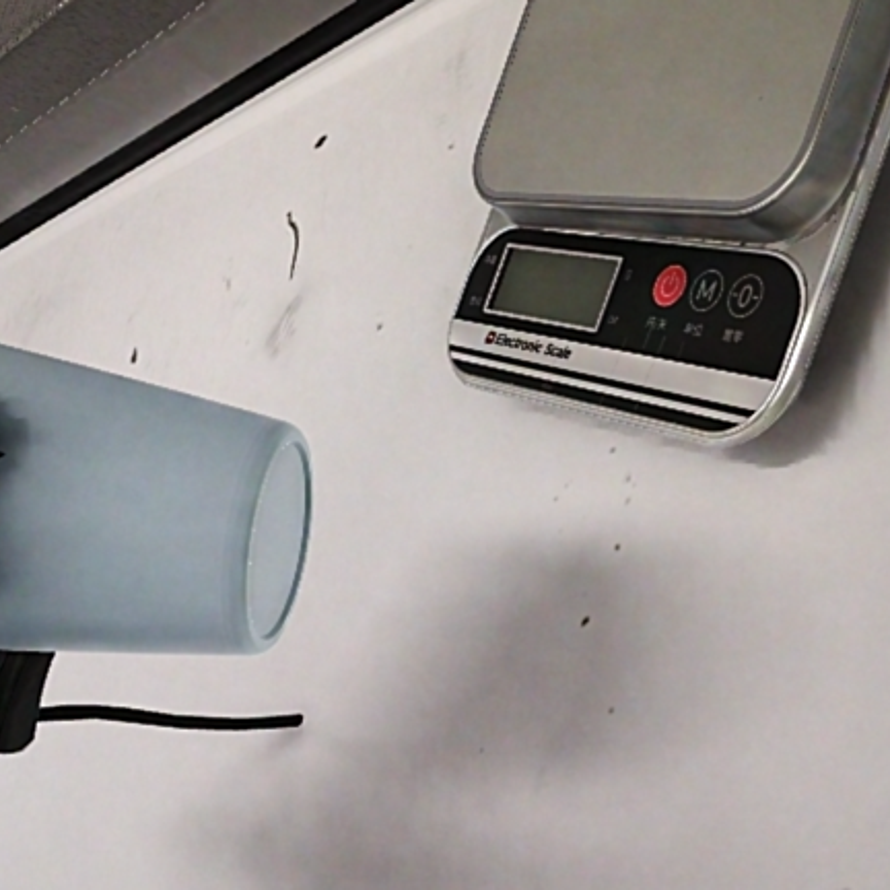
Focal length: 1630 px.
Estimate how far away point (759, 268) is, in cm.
41.4
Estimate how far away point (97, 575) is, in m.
0.362
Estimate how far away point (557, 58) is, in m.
0.485
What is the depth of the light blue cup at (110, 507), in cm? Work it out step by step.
Real size ≈ 6.5 cm
Endpoints: (75, 652), (141, 381)
Size in the image = √((141 - 75)² + (652 - 381)²) = 279 px
Depth = focal length × real size / size in the image = 1630 × 6.5 / 279 = 38.0 cm
